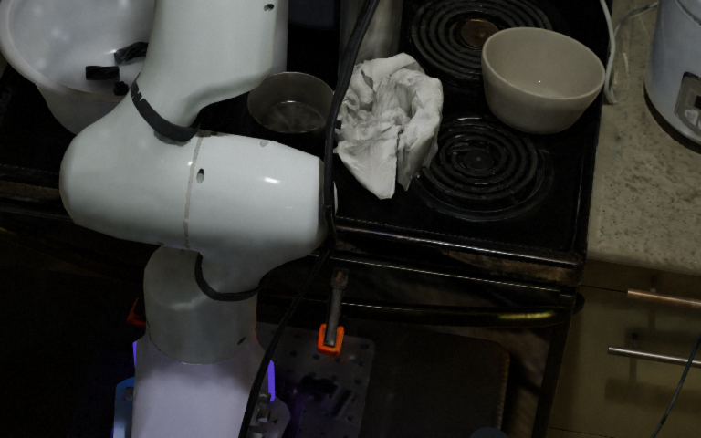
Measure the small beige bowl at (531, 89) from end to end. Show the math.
Actual span ≈ 15.0 cm
Endpoints: (483, 80), (605, 80)
Span in the image = 605 − 483 = 122 px
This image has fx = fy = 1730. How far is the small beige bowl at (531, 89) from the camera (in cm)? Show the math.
Distance from the camera = focal length × actual span / span in the image = 1730 × 15.0 / 122 = 212.7 cm
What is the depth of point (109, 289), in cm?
201.6
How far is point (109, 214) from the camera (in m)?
1.567
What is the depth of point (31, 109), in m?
2.174
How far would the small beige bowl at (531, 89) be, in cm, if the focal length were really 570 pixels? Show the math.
Distance from the camera = focal length × actual span / span in the image = 570 × 15.0 / 122 = 70.1 cm
